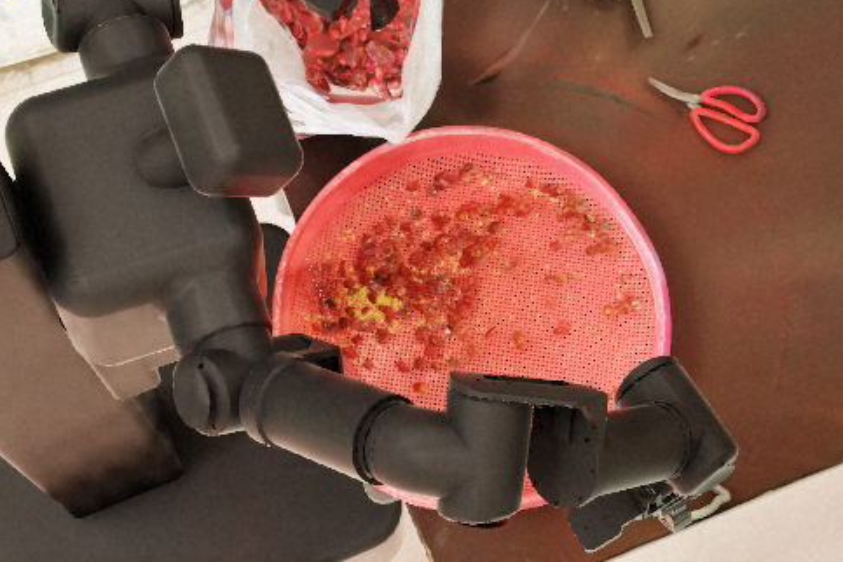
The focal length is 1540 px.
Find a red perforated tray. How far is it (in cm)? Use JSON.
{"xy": [320, 212], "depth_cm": 203.3}
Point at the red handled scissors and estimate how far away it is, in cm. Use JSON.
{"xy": [695, 112], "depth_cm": 214.5}
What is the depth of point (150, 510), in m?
2.366
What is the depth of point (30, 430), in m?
1.896
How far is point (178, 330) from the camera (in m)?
1.530
